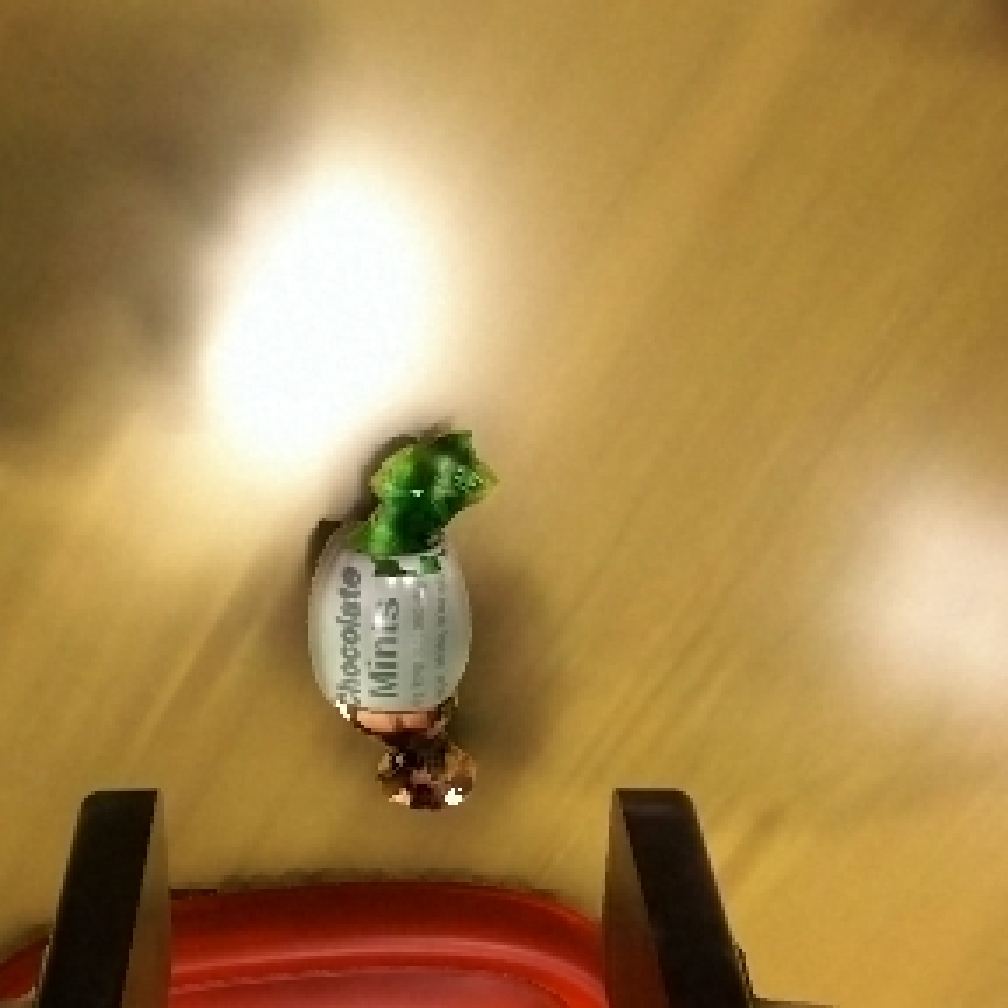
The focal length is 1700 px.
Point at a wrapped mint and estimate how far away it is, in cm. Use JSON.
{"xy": [393, 680], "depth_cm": 22.0}
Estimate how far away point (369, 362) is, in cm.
21.7
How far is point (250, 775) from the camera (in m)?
0.245
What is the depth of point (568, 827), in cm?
24.9
